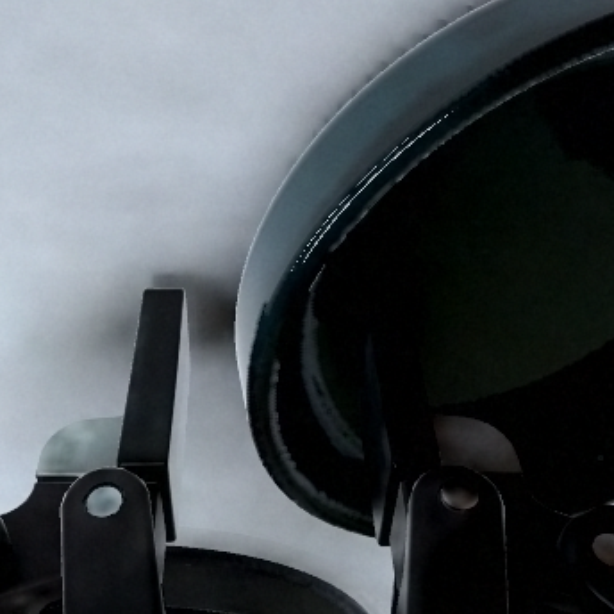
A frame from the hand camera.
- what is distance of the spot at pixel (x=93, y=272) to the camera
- 14.3 centimeters
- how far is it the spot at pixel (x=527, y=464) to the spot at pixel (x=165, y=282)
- 10.0 centimeters
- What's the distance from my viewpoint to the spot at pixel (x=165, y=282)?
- 15.0 centimeters
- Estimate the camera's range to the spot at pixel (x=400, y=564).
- 12.3 centimeters
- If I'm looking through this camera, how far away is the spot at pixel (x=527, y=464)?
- 20.2 centimeters
